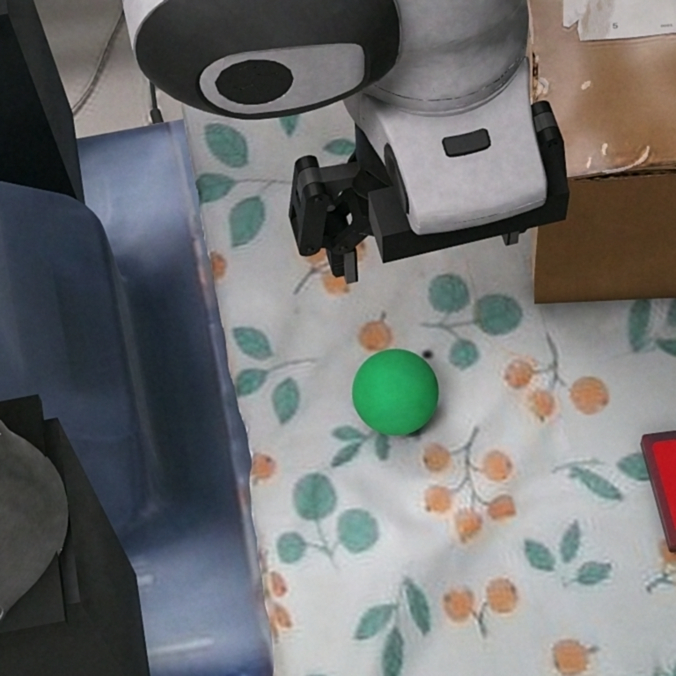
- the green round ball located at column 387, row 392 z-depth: 1.22 meters
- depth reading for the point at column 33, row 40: 1.60 meters
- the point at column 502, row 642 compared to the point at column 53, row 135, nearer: the point at column 502, row 642
